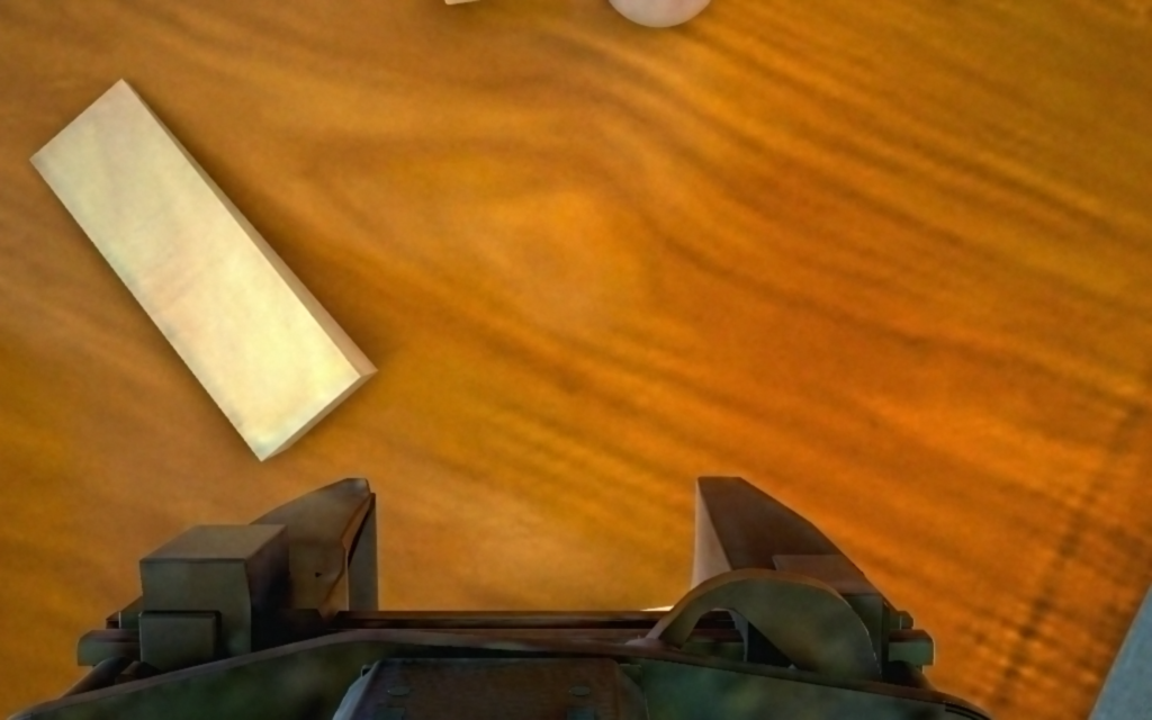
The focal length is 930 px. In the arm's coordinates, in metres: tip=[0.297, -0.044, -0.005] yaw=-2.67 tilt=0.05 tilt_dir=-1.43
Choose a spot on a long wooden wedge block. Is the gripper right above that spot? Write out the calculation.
Long wooden wedge block: pixel (168, 244)
Where the gripper would land: (544, 480)
Offset right in the image ≈ -0.085 m
Offset up in the image ≈ 0.057 m
Image right, in the arm's axes = (cos(yaw), sin(yaw)) = (cos(-2.67), sin(-2.67)) = (-0.891, -0.454)
Image up, in the arm's axes = (-sin(yaw), cos(yaw)) = (0.454, -0.891)
Move = offset right × image right + offset up × image up = -0.085 × (-0.891, -0.454) + 0.057 × (0.454, -0.891) = (0.102, -0.012) m
Goal = tip + move = (0.297, -0.044) + (0.102, -0.012) = (0.399, -0.056) m
Distance to move = √(0.102² + (-0.012)²) = 0.103 m
Lined up (within 0.02 m)? 0.103 ≥ 0.02, so no
